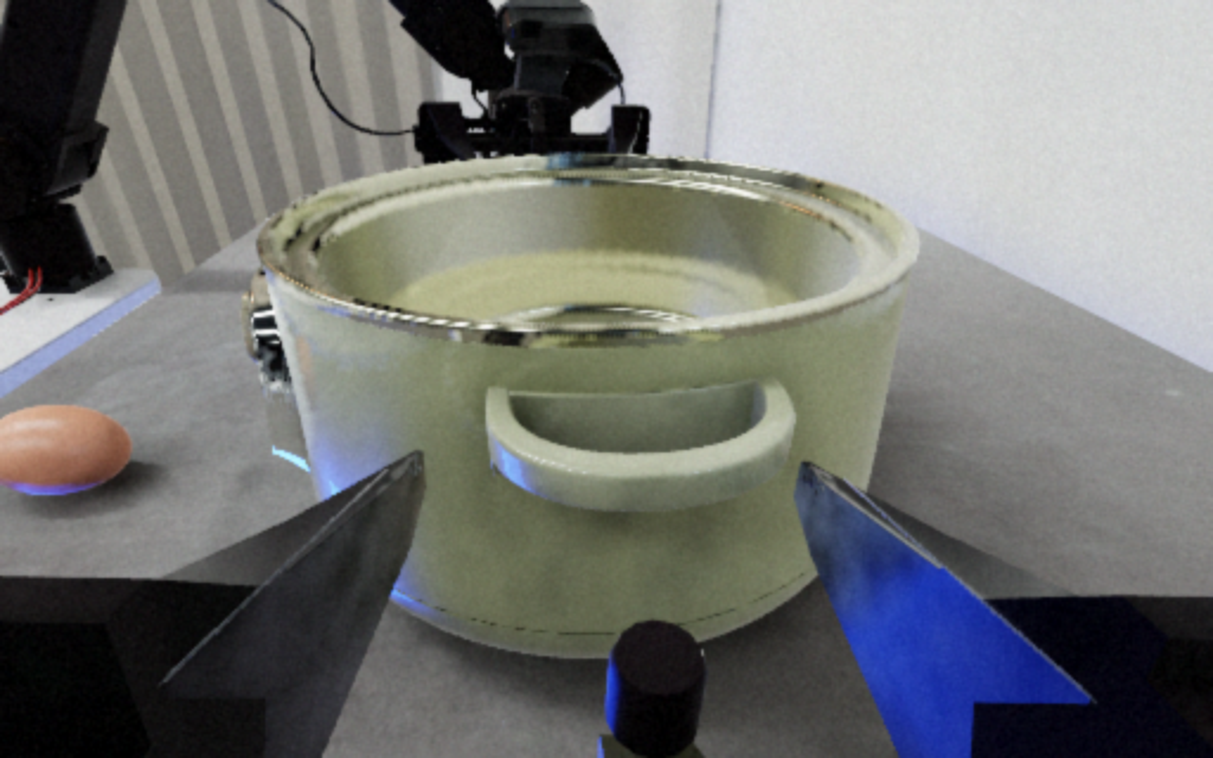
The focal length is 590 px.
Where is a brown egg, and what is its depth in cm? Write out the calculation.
Position in the image: (58, 465)
Edges: (66, 405), (66, 492)
Size in the image = 492 − 405 = 87 px
Actual size ≈ 4.0 cm
Depth = focal length × actual size ÷ size in the image = 590 × 4.0 ÷ 87 = 27.1 cm
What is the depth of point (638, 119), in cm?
42.4
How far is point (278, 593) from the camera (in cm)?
8.4
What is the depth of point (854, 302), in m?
0.16
